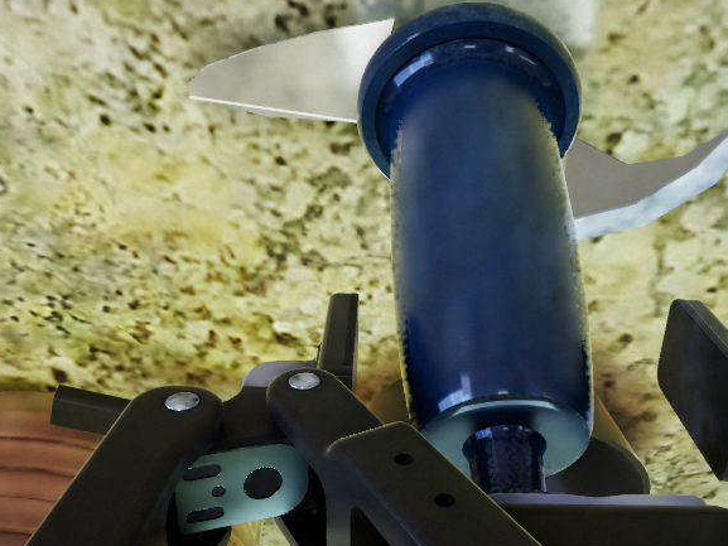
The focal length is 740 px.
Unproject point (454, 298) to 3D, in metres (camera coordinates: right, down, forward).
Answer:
(0.017, 0.005, 0.141)

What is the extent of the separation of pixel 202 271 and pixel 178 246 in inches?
0.58

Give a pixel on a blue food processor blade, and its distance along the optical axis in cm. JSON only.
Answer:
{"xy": [488, 191], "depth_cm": 15.7}

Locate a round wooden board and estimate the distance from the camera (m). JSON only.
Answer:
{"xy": [0, 452], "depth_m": 0.322}

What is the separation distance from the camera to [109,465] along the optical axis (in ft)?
0.32

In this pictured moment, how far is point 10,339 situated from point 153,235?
9.6 cm

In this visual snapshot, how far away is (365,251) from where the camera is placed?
0.908ft

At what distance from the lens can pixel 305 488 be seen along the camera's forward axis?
0.387 ft

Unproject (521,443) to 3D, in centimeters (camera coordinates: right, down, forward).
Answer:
(2.8, 3.1, 13.1)

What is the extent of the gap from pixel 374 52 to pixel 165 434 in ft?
0.45

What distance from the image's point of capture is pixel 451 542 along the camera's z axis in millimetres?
78

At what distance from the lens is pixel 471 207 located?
0.507ft

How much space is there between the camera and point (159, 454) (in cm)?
10.0

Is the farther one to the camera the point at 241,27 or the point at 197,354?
the point at 197,354

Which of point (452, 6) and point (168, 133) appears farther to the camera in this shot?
point (168, 133)

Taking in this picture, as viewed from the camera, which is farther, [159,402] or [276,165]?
[276,165]

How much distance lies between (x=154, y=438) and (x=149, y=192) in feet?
0.56

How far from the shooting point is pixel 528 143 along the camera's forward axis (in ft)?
0.56

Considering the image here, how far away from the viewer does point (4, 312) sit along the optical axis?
30.9 centimetres
